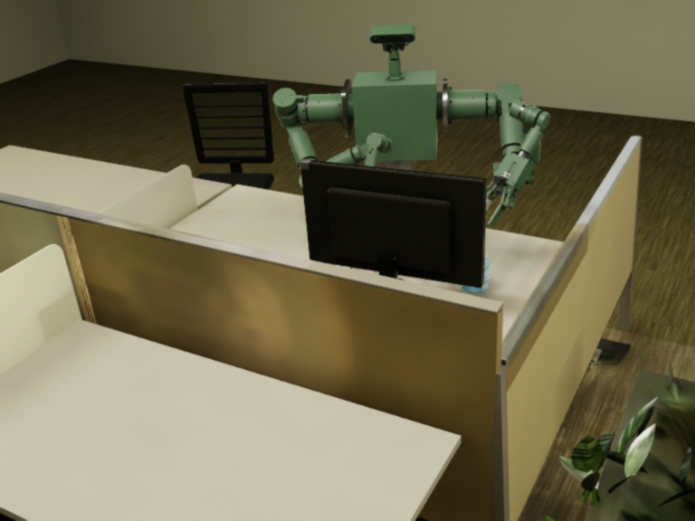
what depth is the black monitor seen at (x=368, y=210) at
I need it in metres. 2.29 m
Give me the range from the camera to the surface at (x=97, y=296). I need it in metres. 2.64 m
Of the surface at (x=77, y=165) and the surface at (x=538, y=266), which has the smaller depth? the surface at (x=538, y=266)
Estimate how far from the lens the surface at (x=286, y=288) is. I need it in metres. 2.18 m
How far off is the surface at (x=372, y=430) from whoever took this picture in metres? 2.07 m
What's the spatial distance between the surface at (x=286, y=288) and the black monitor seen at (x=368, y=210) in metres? 0.34 m
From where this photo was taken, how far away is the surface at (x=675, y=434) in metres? 1.99 m
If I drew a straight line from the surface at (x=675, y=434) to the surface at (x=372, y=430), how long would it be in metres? 0.77 m
